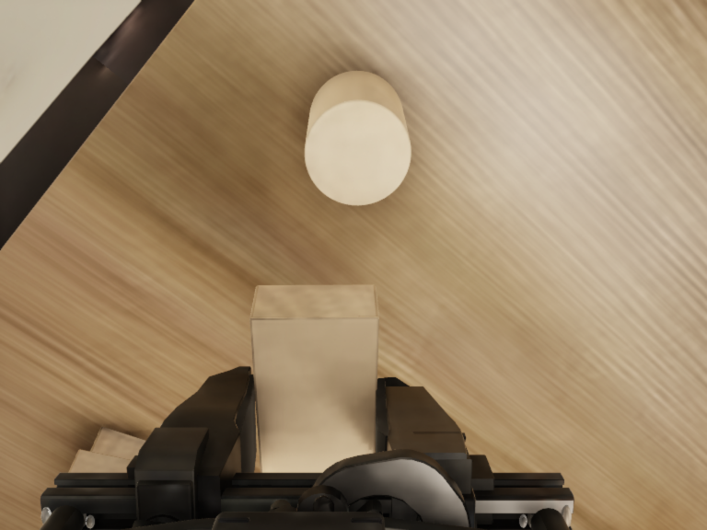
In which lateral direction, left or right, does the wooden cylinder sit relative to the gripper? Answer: right
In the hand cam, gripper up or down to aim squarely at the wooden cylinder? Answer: up
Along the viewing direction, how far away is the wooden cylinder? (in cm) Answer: 18.8
